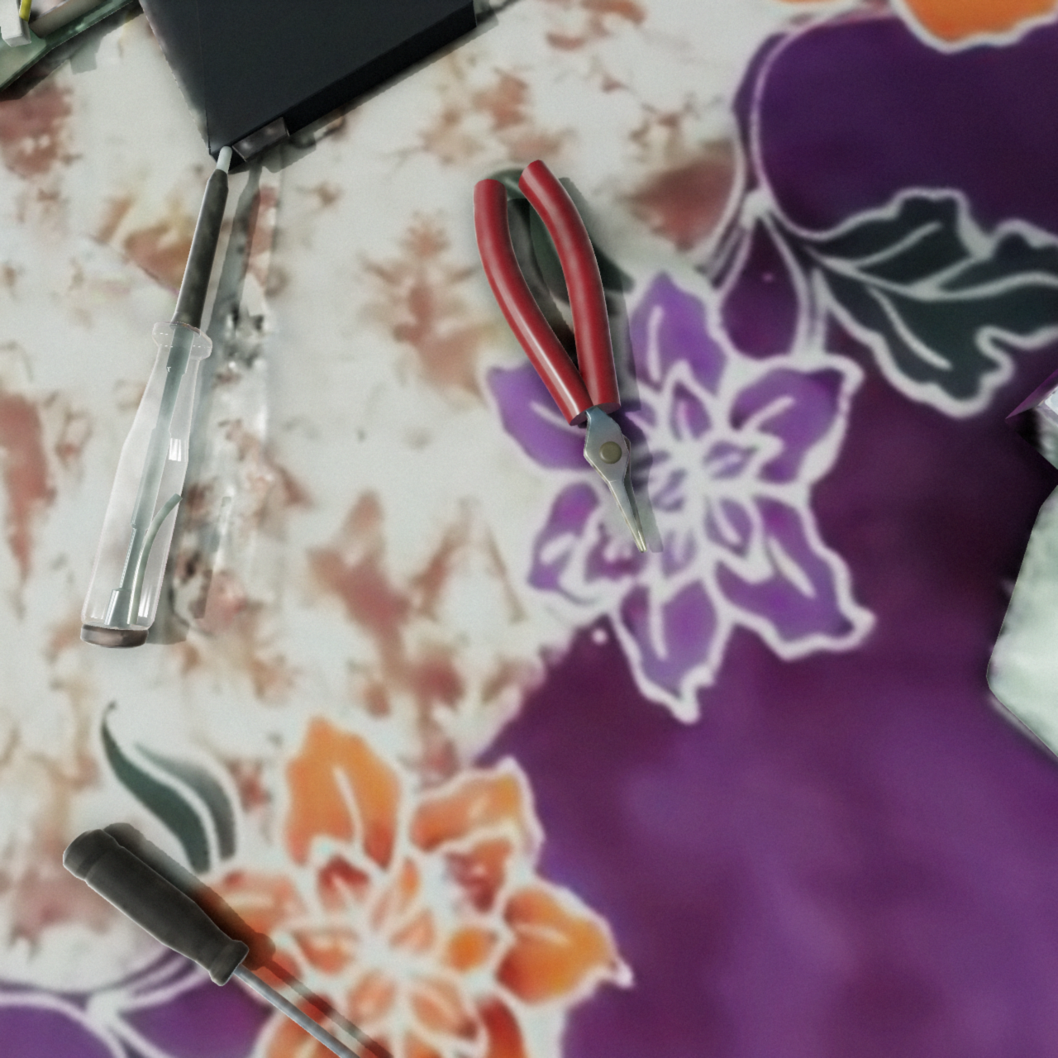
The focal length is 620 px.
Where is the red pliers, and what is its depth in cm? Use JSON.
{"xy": [499, 265], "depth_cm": 15.9}
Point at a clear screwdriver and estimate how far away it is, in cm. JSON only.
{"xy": [131, 526], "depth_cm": 15.3}
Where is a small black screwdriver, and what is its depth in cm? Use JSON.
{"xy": [175, 919], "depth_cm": 14.9}
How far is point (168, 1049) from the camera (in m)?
0.154
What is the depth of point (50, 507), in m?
0.171
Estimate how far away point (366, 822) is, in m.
0.157
